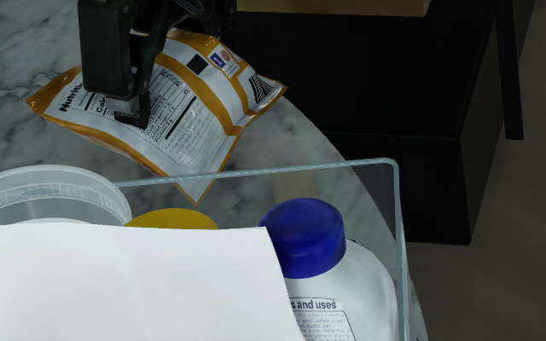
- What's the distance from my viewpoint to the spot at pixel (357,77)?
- 2.12 m
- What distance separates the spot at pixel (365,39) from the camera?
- 2.17 m
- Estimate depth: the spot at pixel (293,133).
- 1.25 m
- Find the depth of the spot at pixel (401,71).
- 2.11 m
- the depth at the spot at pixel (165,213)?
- 0.94 m
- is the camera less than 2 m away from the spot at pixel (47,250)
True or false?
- true
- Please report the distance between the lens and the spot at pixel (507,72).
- 1.69 m
